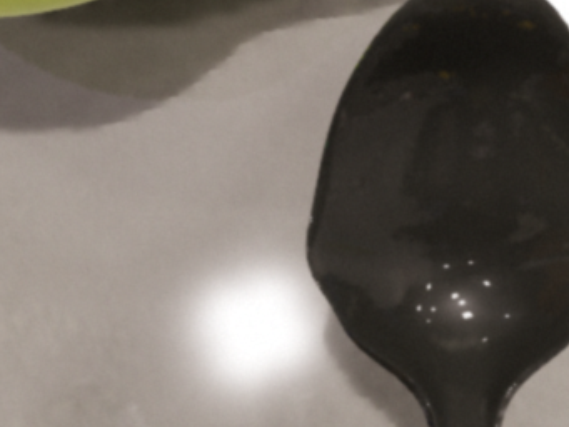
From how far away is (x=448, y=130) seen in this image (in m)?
0.149

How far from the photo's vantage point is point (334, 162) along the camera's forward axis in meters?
0.147

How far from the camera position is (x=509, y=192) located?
0.153m

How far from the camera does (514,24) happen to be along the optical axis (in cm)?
12.8

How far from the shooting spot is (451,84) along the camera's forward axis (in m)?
0.143
